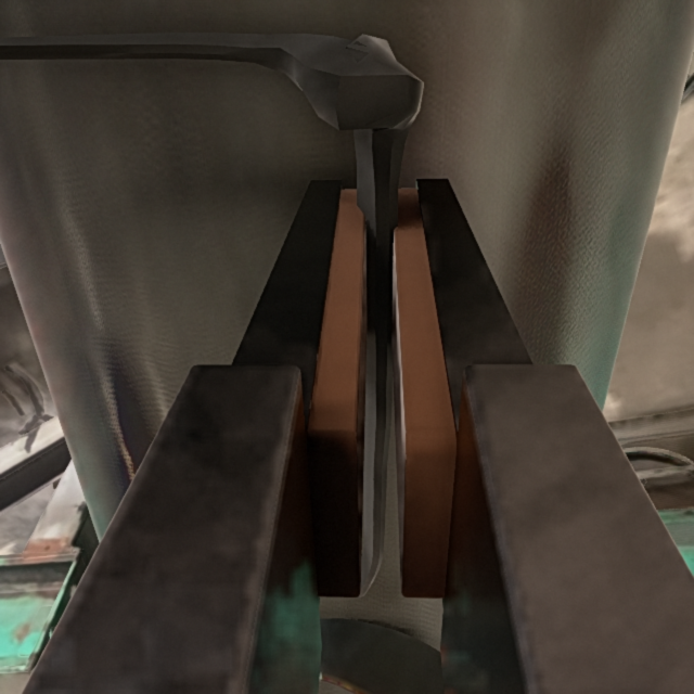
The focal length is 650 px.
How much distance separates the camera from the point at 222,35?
64mm

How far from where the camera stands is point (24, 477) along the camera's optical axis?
61.3 centimetres

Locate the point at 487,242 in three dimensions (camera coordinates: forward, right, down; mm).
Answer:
(98, 21, -16)

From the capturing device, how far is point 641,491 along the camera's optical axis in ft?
0.089

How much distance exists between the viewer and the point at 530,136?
0.092 metres

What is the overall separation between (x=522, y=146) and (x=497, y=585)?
0.078 m

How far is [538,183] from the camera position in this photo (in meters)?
0.097

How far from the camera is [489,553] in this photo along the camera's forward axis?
0.027m

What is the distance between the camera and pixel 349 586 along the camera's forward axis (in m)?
0.046

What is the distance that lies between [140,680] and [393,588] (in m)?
0.123

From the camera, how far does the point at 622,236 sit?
121 millimetres

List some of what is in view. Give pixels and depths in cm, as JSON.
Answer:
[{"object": "dark scrap strips", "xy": [38, 403], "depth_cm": 126.3}]

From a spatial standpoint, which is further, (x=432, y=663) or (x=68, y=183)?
(x=432, y=663)

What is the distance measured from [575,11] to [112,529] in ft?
0.287

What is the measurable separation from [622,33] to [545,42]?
0.016 m

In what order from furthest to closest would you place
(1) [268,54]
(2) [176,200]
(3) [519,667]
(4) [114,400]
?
(4) [114,400] → (2) [176,200] → (1) [268,54] → (3) [519,667]

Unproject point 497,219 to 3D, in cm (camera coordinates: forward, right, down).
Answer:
(9.7, 2.2, -1.9)

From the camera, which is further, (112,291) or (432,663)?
(432,663)
